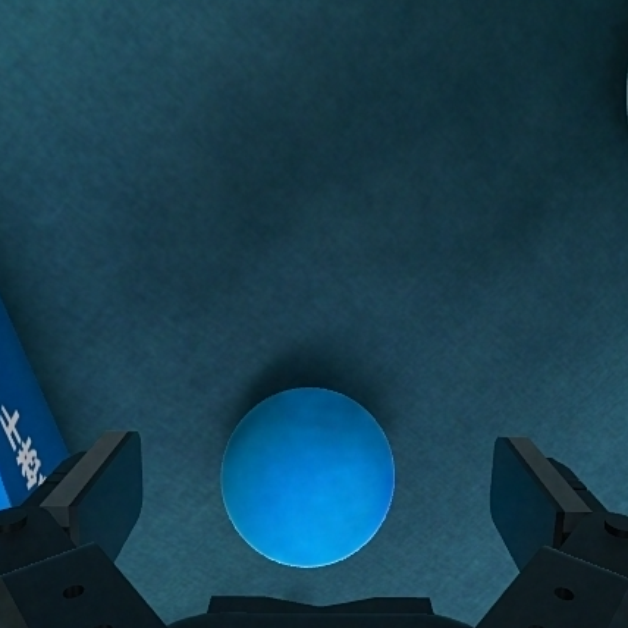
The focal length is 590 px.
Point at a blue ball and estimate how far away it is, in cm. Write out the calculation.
Pixel: (295, 442)
Edges: (308, 387), (308, 567)
Size in pixels = 567 − 387 = 180 px
Actual size ≈ 6.0 cm
Distance = focal length × actual size / size in pixels = 590 × 6.0 / 180 = 19.7 cm
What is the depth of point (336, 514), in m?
0.189
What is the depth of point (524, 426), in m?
0.269
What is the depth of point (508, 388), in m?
0.260
